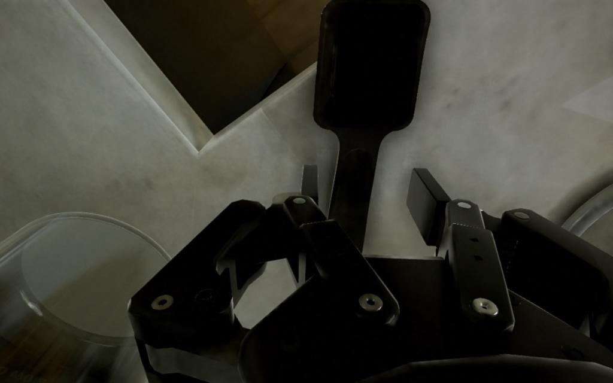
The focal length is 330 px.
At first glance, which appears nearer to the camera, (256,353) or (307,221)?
(256,353)

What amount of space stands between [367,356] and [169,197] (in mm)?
160

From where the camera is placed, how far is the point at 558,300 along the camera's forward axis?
106 millimetres

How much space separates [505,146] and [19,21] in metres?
0.249

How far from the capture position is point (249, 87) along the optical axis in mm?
423

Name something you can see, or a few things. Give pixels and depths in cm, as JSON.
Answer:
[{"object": "black scoop", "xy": [351, 99], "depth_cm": 16.7}]

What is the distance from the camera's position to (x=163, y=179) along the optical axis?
7.49 inches

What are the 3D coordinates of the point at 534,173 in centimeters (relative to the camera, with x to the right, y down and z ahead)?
(12.7, -1.0, 18.6)

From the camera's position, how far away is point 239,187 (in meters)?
0.192

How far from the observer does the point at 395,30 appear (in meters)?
0.147

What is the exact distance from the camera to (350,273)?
0.082 m

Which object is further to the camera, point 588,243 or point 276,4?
point 276,4

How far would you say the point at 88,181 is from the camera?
19.1 cm

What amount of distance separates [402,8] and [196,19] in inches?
12.73

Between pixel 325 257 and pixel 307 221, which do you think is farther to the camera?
pixel 307 221

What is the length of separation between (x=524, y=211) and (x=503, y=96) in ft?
0.245

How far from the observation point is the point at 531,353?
0.234 ft

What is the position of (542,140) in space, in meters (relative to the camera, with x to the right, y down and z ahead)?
(0.126, -0.027, 0.177)
